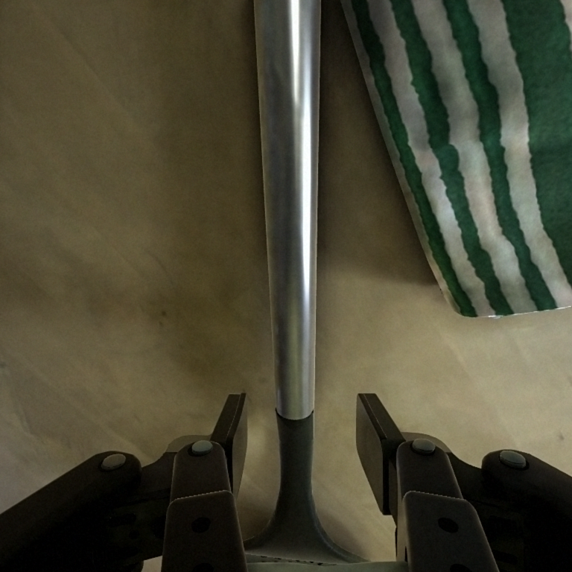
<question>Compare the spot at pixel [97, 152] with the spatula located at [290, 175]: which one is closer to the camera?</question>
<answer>The spatula located at [290, 175].</answer>
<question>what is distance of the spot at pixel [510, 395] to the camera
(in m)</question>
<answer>About 0.165 metres.</answer>
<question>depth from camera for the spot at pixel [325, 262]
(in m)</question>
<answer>About 0.146 metres.</answer>
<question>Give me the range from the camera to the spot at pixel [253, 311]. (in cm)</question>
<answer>About 16.0 centimetres.</answer>
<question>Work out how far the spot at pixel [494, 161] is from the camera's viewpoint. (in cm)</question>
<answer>About 10.2 centimetres.</answer>
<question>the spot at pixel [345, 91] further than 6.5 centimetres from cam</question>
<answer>Yep.</answer>
